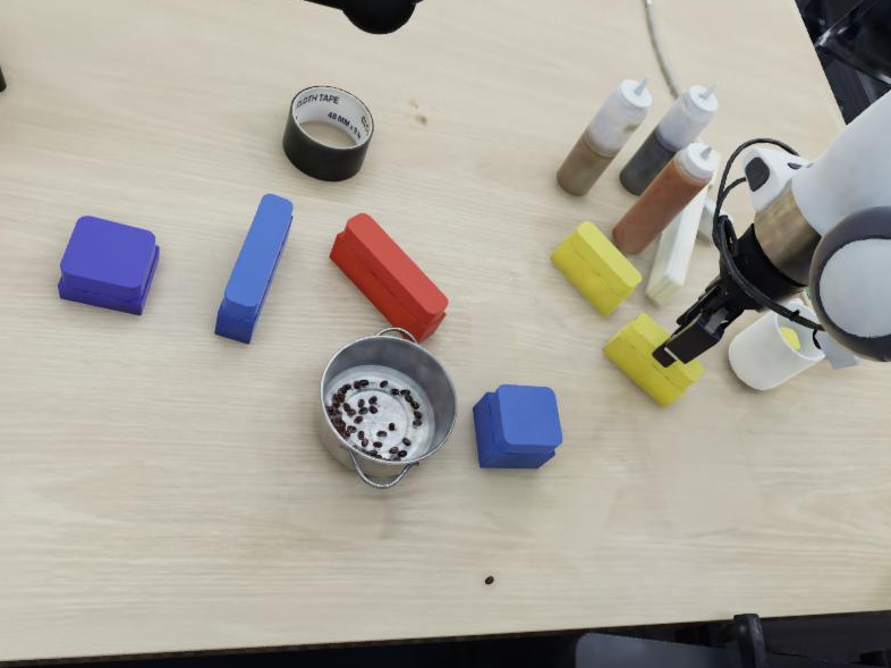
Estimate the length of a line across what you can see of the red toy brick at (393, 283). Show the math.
Actual size ≈ 12.7 cm
Edges: (343, 230), (436, 329)
Apparent size = √((436 - 343)² + (329 - 230)²) = 136 px
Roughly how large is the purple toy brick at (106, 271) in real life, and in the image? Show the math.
Actual size ≈ 7.3 cm
Edges: (98, 307), (119, 223)
Apparent size = √((119 - 98)² + (307 - 223)²) = 87 px
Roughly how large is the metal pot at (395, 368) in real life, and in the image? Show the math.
Actual size ≈ 12.4 cm
Edges: (333, 454), (432, 355)
Apparent size = √((432 - 333)² + (454 - 355)²) = 140 px
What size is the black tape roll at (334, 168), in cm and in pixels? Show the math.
Actual size ≈ 10.0 cm
Edges: (313, 177), (341, 89)
Apparent size = √((341 - 313)² + (177 - 89)²) = 92 px
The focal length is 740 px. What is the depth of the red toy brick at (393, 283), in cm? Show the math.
Distance from the camera = focal length × actual size / apparent size = 740 × 12.7 / 136 = 69.1 cm
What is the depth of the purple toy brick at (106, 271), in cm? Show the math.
Distance from the camera = focal length × actual size / apparent size = 740 × 7.3 / 87 = 62.1 cm
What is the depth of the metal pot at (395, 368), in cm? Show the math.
Distance from the camera = focal length × actual size / apparent size = 740 × 12.4 / 140 = 65.5 cm
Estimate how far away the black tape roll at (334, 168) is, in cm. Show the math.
Distance from the camera = focal length × actual size / apparent size = 740 × 10.0 / 92 = 80.4 cm
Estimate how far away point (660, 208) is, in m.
0.840
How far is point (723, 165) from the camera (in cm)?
107.8
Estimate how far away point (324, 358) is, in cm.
68.4
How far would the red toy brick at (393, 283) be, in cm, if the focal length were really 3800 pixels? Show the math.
Distance from the camera = focal length × actual size / apparent size = 3800 × 12.7 / 136 = 354.9 cm
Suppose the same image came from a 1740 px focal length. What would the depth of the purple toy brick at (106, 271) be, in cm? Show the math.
Distance from the camera = focal length × actual size / apparent size = 1740 × 7.3 / 87 = 146.0 cm
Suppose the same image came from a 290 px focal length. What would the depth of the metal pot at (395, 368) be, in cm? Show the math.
Distance from the camera = focal length × actual size / apparent size = 290 × 12.4 / 140 = 25.7 cm
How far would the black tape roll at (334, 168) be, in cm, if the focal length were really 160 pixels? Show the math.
Distance from the camera = focal length × actual size / apparent size = 160 × 10.0 / 92 = 17.4 cm
